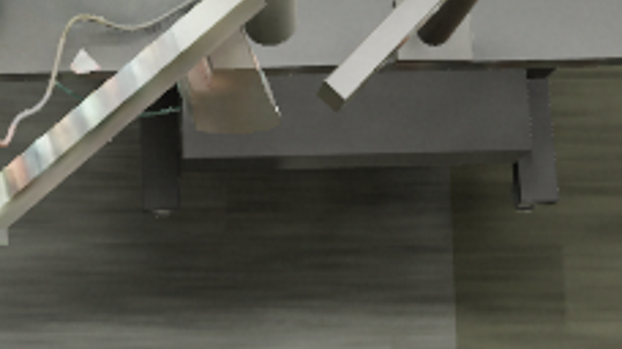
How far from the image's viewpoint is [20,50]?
808mm

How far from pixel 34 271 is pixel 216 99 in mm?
1311

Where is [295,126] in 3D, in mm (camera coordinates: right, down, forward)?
(-28, -80, 1548)

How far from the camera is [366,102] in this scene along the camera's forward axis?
5.169 feet

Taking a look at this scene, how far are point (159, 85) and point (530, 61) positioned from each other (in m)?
0.508

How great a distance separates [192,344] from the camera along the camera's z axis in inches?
68.04

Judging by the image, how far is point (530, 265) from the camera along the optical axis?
185.7 cm

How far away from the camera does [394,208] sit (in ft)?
6.059

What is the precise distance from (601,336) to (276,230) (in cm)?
66.3

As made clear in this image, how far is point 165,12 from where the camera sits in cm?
83.6

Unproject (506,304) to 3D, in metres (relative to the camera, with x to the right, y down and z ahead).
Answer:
(0.377, 0.258, 1.833)

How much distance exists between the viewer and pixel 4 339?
1678 millimetres

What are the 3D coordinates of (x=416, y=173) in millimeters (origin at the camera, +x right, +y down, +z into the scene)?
(206, 0, 1870)

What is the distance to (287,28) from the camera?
0.522m

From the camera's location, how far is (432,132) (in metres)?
1.578
